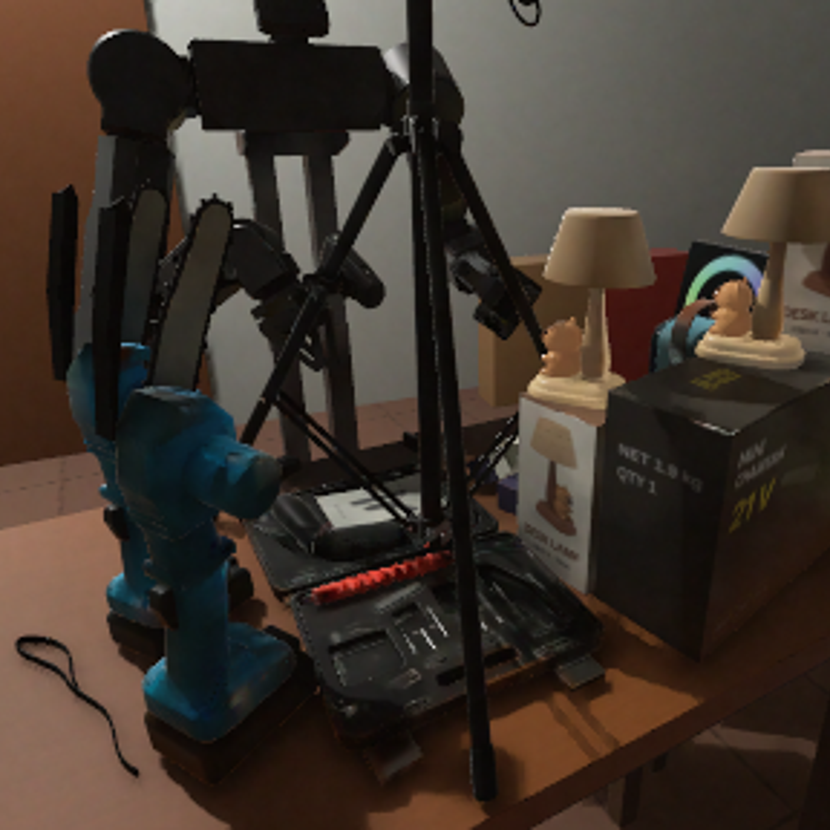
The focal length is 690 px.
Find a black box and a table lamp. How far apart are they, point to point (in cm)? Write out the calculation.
Black box: at (690, 517), depth: about 56.2 cm
Table lamp: at (782, 214), depth: about 58.4 cm
Gap in the image plane: about 26.5 cm
Depth gap = 58.4 - 56.2 = 2.2 cm
Total distance = sqrt(gap in the image plane^2 + depth gap^2) = sqrt(26.5^2 + 2.2^2) = 26.6 cm
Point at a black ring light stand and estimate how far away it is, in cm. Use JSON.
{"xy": [439, 338], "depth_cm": 51.8}
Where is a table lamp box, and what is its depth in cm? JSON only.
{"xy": [560, 459], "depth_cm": 66.3}
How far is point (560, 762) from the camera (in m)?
0.51
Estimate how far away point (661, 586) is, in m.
0.61
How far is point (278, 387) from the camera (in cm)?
70.6
